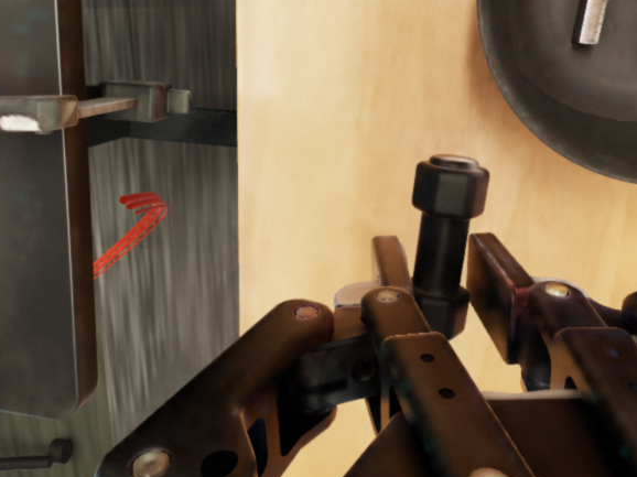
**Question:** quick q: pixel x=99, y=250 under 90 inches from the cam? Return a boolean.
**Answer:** true

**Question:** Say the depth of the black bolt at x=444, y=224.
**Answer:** 15.6 centimetres

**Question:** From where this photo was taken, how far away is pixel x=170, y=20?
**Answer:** 103.4 centimetres

